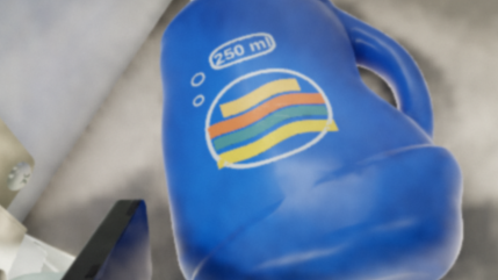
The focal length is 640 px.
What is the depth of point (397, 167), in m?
0.144
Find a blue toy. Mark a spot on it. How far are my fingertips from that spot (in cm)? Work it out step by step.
Where the fingertips would meet: pixel (332, 215), depth: about 16.0 cm
Blue toy: pixel (274, 66), depth: about 16.0 cm
Ahead = object depth - fingertip depth = 16.0 - 16.0 = 0.0 cm
Right of the fingertips: about -1.4 cm
Down from the fingertips: about -3.7 cm
Distance = sqrt(ahead^2 + right^2 + down^2) = sqrt(0.0^2 + (-1.4)^2 + (-3.7)^2) = 4.0 cm
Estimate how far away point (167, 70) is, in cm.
17.4
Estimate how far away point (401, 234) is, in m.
0.138
